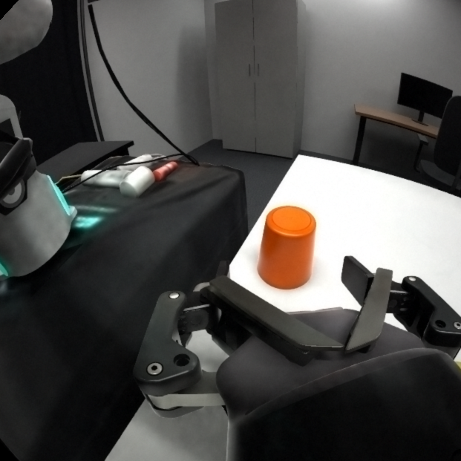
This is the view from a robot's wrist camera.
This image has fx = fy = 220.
[request] Actual length of the orange cup at pixel (296, 250), please. Reply in plain English.
[reply] From one end to the other, the orange cup at pixel (296, 250) is roughly 0.104m.
[request] Any idea how wide the orange cup at pixel (296, 250) is? Reply in plain English.
[reply] For the orange cup at pixel (296, 250), the width is 0.065m.
[request] In the actual world, the orange cup at pixel (296, 250) is how far from the white cylinder at pixel (135, 189)? Reply in plain English.
[reply] The straight-line distance between the orange cup at pixel (296, 250) and the white cylinder at pixel (135, 189) is 0.278m.
[request] Compute the depth of the orange cup at pixel (296, 250) in camera coordinates. Reply in plain English.
[reply] In this image, the depth of the orange cup at pixel (296, 250) is roughly 0.237m.
